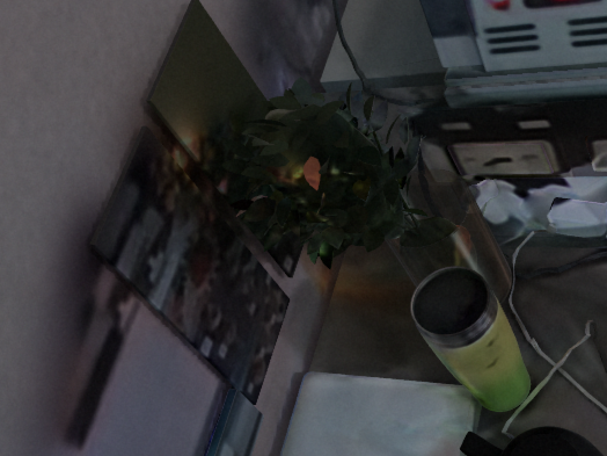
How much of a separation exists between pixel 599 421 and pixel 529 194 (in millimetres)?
312

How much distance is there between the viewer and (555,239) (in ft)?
4.308

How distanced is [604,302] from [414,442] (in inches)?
11.06

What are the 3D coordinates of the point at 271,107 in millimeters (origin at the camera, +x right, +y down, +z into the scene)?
(-35, -131, 1121)

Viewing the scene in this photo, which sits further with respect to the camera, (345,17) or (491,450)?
(345,17)

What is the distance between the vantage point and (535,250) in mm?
1342

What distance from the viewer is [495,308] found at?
1.097m

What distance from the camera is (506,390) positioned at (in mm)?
1189

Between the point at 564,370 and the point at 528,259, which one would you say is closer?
the point at 564,370

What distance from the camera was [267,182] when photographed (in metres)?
1.060

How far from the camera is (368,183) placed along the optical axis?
3.472 feet

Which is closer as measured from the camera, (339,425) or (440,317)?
(440,317)

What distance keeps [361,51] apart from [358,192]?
38.8 cm

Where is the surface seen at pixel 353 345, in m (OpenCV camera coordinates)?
(0.065, 0.154, 1.373)

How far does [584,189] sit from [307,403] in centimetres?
43.8

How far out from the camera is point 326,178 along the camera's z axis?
109.6cm

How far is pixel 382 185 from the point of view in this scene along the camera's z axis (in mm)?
1136
